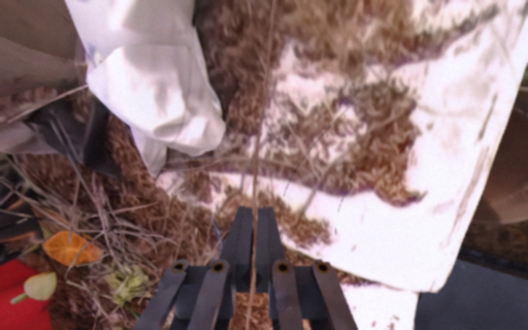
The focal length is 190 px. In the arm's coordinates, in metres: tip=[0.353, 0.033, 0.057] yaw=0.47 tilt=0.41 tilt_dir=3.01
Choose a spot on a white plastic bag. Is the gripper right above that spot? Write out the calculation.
White plastic bag: pixel (126, 75)
Spot straight below the gripper: (278, 197)
Error right in the image ≈ -0.088 m
Error up in the image ≈ 0.111 m
Image right, in the arm's axes = (cos(yaw), sin(yaw)) = (cos(0.47), sin(0.47)) = (0.892, 0.453)
Image up, in the arm's axes = (-sin(yaw), cos(yaw)) = (-0.453, 0.892)
Move = error right × image right + error up × image up = -0.088 × (0.892, 0.453) + 0.111 × (-0.453, 0.892) = (-0.129, 0.059) m
Target = tip + move = (0.353, 0.033) + (-0.129, 0.059) = (0.224, 0.092) m
Distance to move = √((-0.129)² + 0.059²) = 0.142 m
Lined up (within 0.02 m)? 0.142 ≥ 0.02, so no
